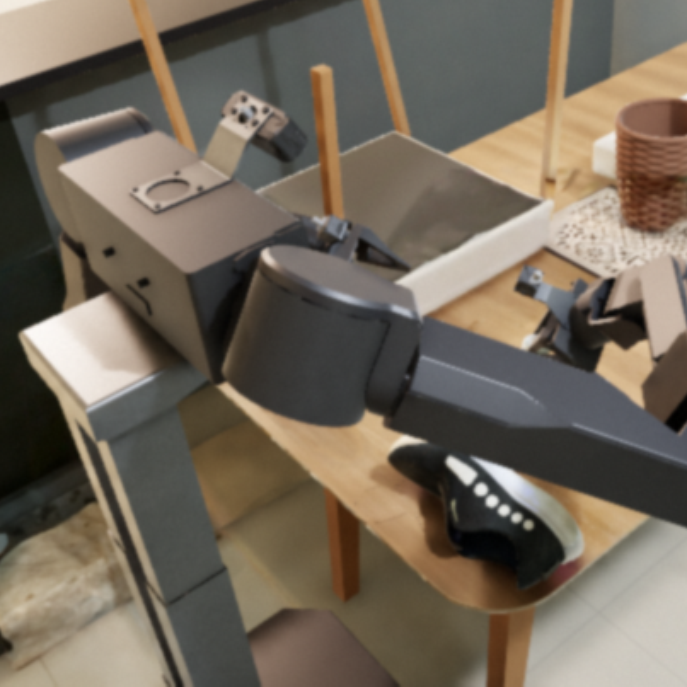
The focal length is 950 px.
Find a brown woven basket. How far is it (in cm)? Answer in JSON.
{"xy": [663, 169], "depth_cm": 157.9}
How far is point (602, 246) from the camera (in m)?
1.66
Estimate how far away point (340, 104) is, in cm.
251.7
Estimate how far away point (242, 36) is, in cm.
224.8
